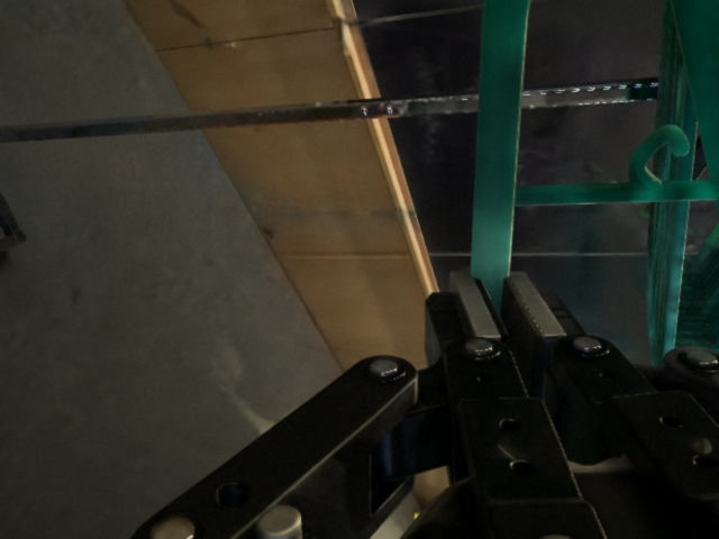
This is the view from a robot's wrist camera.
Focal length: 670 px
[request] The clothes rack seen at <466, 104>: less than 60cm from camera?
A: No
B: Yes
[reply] A: No
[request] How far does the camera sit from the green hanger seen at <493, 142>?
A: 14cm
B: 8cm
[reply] A: 14cm
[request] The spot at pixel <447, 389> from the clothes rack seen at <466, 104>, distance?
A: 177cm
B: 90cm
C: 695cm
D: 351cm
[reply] B: 90cm
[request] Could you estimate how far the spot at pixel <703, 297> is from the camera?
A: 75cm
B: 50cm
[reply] A: 75cm
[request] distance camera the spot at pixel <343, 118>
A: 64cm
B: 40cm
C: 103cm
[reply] C: 103cm
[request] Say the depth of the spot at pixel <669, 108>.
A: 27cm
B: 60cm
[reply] B: 60cm
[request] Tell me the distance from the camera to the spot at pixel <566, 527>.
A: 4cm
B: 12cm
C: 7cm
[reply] C: 7cm
